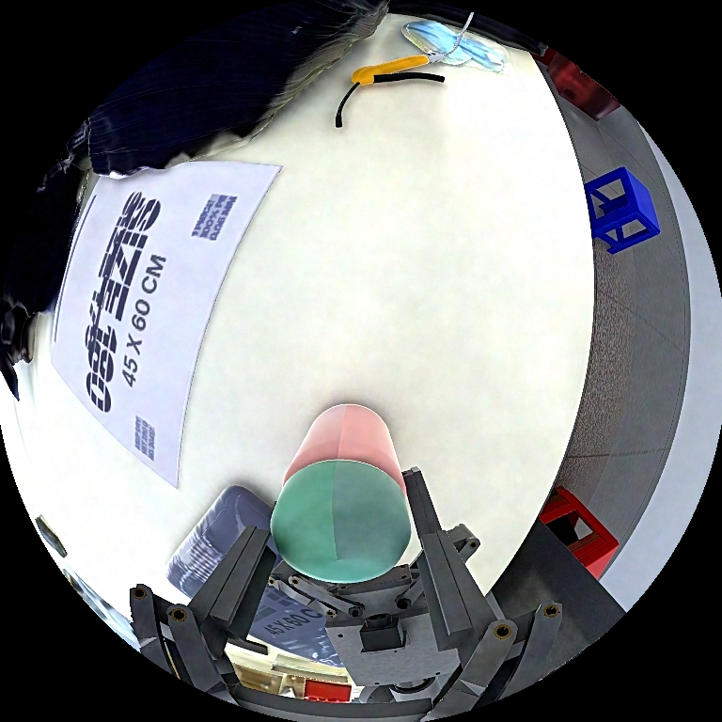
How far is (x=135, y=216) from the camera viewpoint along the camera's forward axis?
0.22m

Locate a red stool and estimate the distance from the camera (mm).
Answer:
(545, 518), 883 mm

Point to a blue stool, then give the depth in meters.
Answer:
[597,228], 0.835 meters

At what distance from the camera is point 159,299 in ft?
0.75

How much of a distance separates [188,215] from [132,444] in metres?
0.32

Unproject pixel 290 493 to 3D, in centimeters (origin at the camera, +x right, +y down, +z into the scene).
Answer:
(-3.3, 6.2, 10.4)

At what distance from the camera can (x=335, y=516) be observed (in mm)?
91

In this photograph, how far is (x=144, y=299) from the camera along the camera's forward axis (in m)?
0.23

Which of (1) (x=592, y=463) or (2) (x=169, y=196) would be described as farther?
(1) (x=592, y=463)

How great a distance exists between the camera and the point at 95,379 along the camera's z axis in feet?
0.77

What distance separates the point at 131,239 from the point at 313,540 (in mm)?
412

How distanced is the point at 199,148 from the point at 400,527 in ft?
1.46

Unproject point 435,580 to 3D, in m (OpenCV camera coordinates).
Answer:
(0.029, 0.085, 0.068)

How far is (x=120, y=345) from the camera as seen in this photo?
0.23m

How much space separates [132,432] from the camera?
242 millimetres

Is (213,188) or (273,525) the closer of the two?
(273,525)

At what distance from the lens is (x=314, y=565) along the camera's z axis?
91 millimetres

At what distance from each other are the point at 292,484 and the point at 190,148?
41.4 centimetres

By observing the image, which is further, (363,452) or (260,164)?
(260,164)
